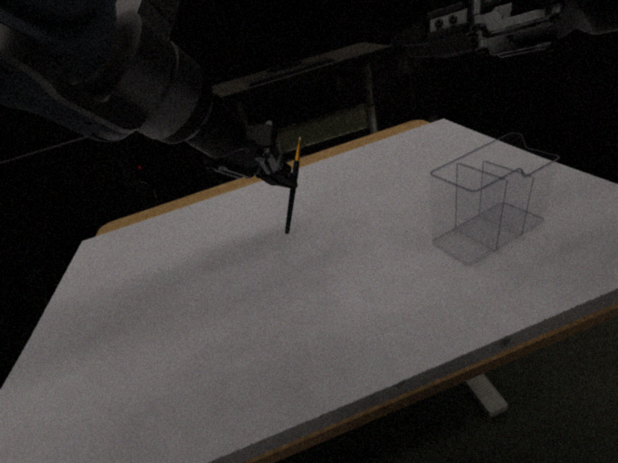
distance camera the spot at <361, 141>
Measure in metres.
0.78m
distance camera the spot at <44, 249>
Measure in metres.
1.38m
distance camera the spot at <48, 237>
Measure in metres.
1.59m
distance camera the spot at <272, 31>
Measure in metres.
1.66m
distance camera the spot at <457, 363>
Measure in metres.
0.29m
